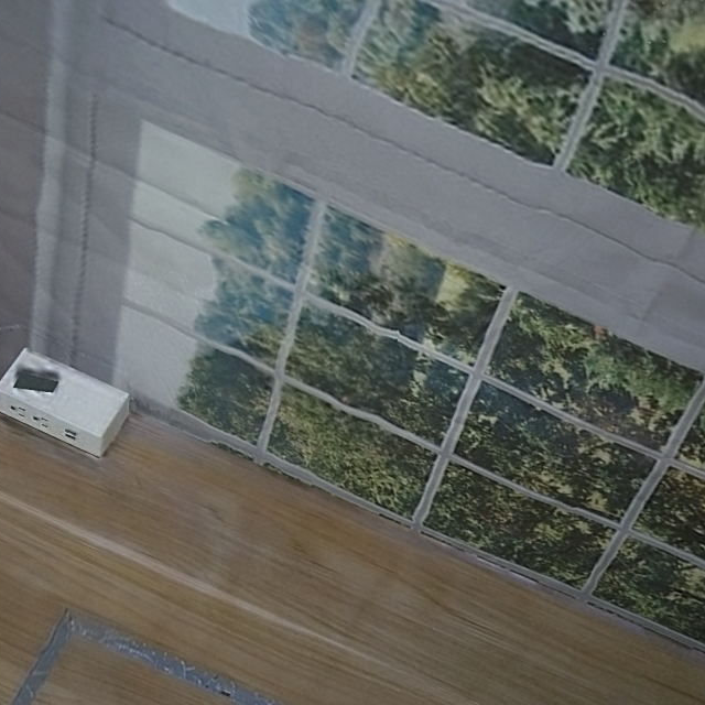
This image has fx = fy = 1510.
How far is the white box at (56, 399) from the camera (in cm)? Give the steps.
Actual size ≈ 14.5 cm
Edge pixels: (4, 375), (119, 428)
Size in pixels = √((119 - 4)² + (428 - 375)²) = 127 px
Distance = focal length · actual size / size in pixels = 1510 · 14.5 / 127 = 172.4 cm
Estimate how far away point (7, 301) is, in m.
1.784
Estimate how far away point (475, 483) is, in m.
1.630
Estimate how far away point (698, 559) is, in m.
1.570
